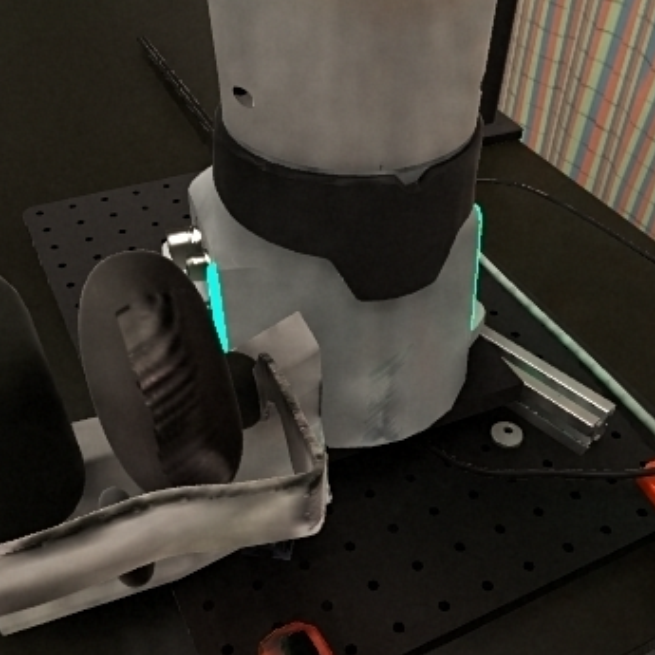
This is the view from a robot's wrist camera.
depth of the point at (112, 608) 34.6 cm
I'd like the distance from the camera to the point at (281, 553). 35.1 cm
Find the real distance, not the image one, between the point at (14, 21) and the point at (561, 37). 94.0 cm
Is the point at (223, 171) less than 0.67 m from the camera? yep
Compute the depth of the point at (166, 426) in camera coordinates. 19.5 cm
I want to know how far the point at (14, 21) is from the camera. 94.3 cm
